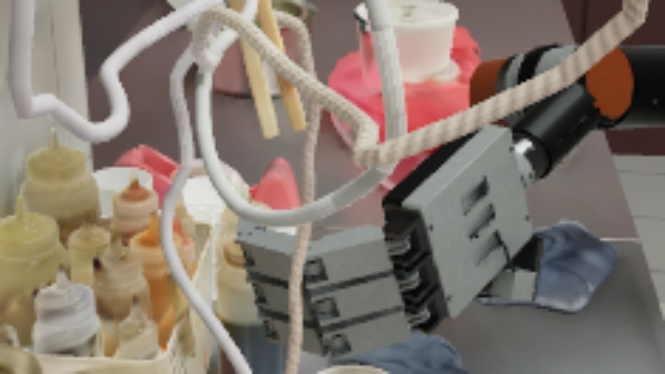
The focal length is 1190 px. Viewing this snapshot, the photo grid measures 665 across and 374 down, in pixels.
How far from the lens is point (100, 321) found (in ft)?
3.068

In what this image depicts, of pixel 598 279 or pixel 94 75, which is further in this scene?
pixel 94 75

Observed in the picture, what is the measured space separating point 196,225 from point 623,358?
427 mm

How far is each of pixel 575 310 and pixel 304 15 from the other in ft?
2.690

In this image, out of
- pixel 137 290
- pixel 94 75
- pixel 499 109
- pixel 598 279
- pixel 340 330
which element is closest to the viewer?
pixel 499 109

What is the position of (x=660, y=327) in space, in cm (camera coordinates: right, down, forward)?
(32.7, 13.9, 120.0)

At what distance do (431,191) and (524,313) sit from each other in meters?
0.427

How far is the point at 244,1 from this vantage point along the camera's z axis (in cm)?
30.5

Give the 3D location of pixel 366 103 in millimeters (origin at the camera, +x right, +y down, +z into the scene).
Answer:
(46, -114, 1623)

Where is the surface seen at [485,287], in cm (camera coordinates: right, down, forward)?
(11.7, 7.7, 92.0)

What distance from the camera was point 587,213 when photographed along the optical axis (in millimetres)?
1436

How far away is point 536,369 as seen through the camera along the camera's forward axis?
1.129 m

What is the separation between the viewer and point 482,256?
894mm

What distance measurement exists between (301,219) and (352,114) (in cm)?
4.0

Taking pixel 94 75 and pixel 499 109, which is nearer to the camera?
pixel 499 109

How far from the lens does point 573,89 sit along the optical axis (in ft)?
3.163

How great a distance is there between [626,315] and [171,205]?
2.976ft

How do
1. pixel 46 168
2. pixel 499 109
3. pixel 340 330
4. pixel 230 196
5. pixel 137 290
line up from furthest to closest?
pixel 46 168 > pixel 137 290 > pixel 340 330 > pixel 230 196 > pixel 499 109

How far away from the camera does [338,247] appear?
0.815 meters

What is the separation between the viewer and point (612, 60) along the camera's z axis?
3.298 ft

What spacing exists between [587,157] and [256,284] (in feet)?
2.709

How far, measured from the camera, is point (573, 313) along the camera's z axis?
1.221m

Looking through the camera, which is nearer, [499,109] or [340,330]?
[499,109]
